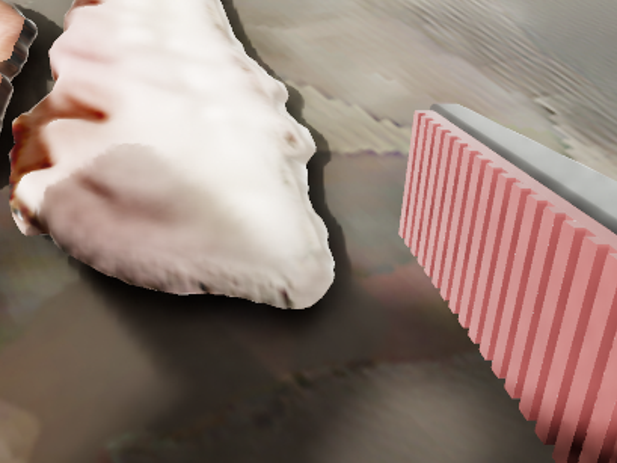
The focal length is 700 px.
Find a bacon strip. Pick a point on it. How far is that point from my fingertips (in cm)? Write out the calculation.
Where the fingertips would meet: at (200, 161), depth ≈ 12.3 cm
Bacon strip: at (112, 148), depth ≈ 14.1 cm
Forward = object depth − fingertip depth = 14.1 − 12.3 = 1.8 cm
Right of the fingertips ≈ -1.9 cm
Down from the fingertips ≈ -0.6 cm
Distance = √(forward² + right² + down²) = √(1.8² + (-1.9)² + (-0.6)²) = 2.7 cm
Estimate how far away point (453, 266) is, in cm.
9.6
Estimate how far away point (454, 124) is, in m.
0.10
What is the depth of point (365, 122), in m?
0.16
